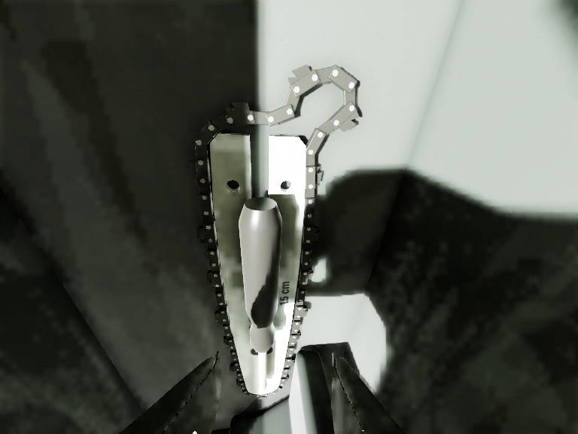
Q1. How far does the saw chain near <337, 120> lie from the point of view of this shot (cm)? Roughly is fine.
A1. About 7 cm.

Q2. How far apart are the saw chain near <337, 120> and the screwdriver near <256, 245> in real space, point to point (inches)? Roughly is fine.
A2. It comes to 2 in.

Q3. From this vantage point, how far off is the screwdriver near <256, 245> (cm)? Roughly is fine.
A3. Maybe 7 cm.

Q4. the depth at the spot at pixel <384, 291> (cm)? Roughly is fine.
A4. Somewhere near 10 cm.

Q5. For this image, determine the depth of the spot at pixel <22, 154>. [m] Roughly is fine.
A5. Roughly 0.07 m.

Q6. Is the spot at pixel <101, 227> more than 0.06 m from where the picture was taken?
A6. Yep

